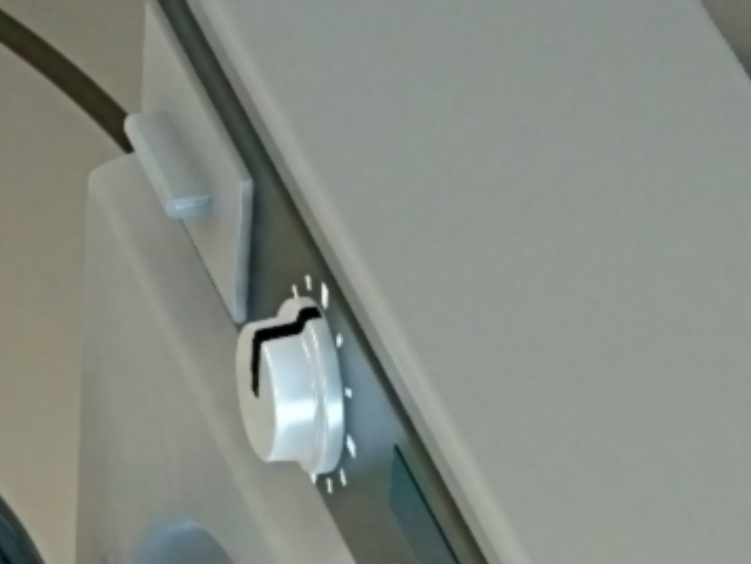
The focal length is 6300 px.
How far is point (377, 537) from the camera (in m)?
1.744
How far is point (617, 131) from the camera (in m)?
1.793
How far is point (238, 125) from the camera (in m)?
1.822
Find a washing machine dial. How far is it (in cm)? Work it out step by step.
Position in the image: (272, 409)
Endpoints: (281, 305), (297, 460)
Apparent span = √((297 - 281)² + (460 - 305)²) = 156 px
True span ≈ 4.5 cm
Distance = focal length × true span / apparent span = 6300 × 4.5 / 156 = 181.7 cm
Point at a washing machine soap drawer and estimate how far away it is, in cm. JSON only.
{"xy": [198, 139], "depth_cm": 184.9}
